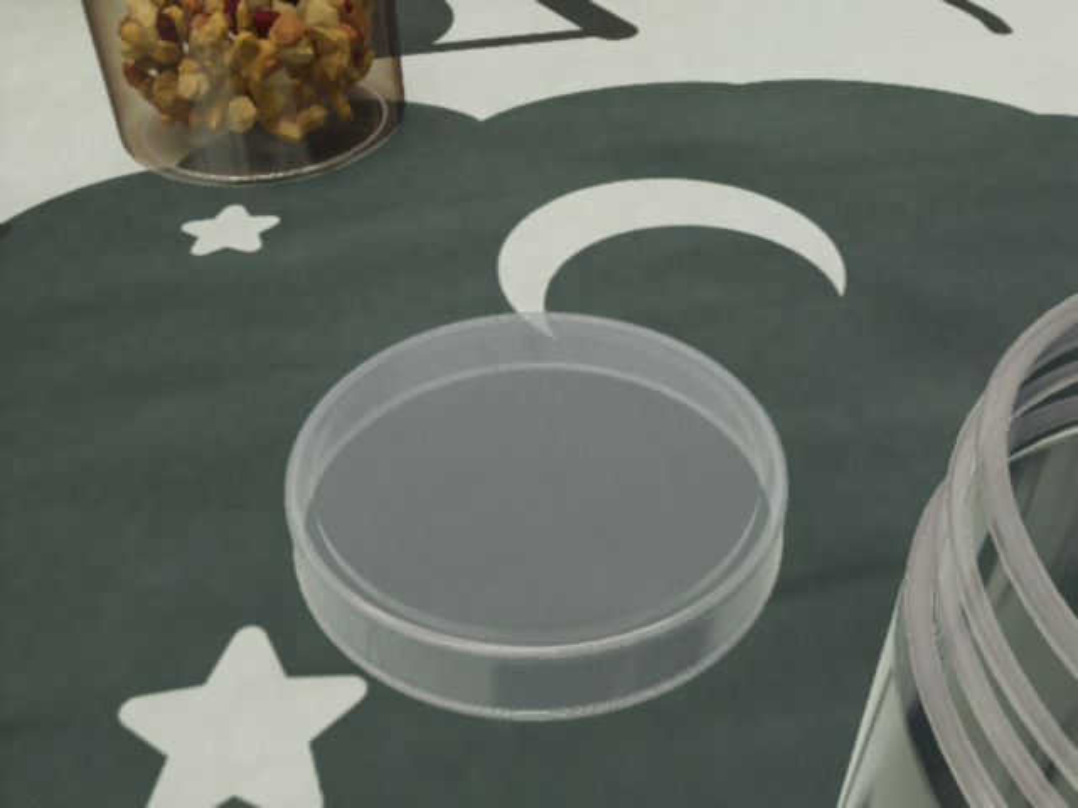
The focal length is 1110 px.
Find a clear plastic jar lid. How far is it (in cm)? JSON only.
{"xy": [570, 468], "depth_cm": 18.3}
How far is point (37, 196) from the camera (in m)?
0.288
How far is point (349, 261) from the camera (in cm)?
26.1
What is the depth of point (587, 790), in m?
0.155
